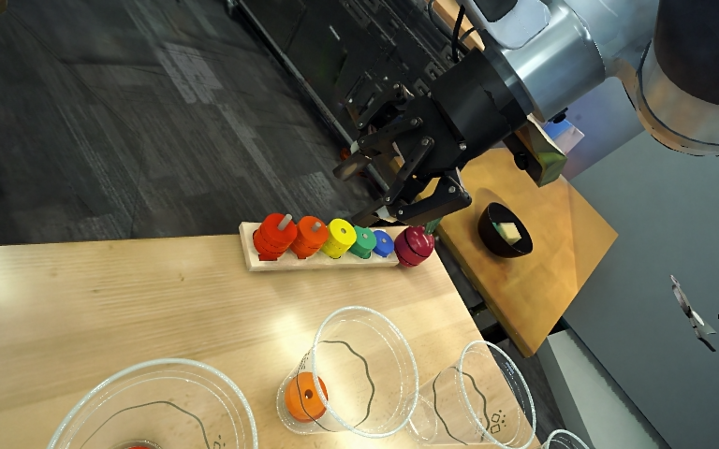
- point (403, 437) depth: 14.9 in
- point (275, 288) depth value: 15.5 in
- camera depth of the orange disc located at (303, 224): 16.1 in
- real distance point (256, 346) to the black bowl located at (495, 247): 31.1 in
